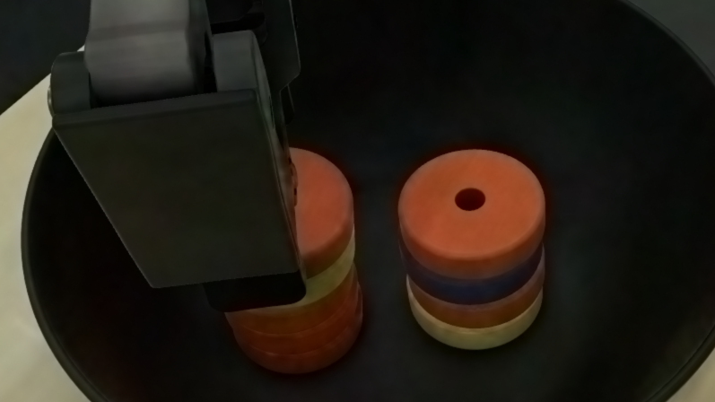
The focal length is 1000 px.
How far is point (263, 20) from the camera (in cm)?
23.2
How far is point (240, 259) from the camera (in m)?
0.162
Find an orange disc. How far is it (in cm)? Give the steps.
Location: (501, 229)
Opposite edges: (398, 214), (545, 214)
Size in the image = 545 - 398 = 147 px
Real size ~ 3.6 cm
Distance = focal length * real size / size in the image = 1000 * 3.6 / 147 = 24.5 cm
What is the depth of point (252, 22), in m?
0.233
